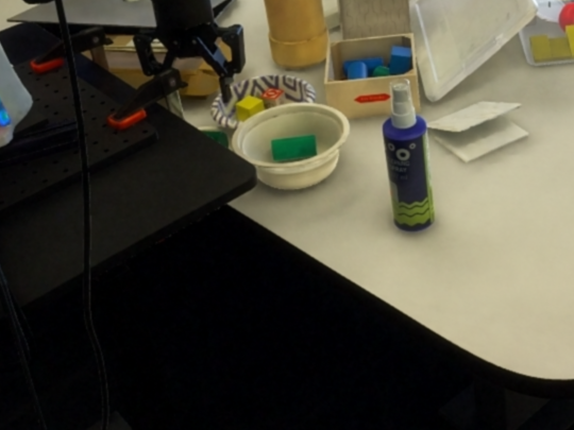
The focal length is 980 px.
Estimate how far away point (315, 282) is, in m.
2.249
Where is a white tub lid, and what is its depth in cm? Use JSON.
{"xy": [483, 1], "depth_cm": 147.6}
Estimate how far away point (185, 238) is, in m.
2.449
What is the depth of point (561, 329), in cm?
100.2
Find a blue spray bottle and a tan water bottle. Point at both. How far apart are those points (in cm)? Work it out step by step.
Blue spray bottle: pixel (412, 170), depth ≈ 111.6 cm
Tan water bottle: pixel (306, 21), depth ≈ 150.6 cm
Gap in the image plane ≈ 25.4 cm
Depth gap = 150.6 - 111.6 = 39.0 cm
Straight-line distance = sqrt(gap in the image plane^2 + depth gap^2) = sqrt(25.4^2 + 39.0^2) = 46.5 cm
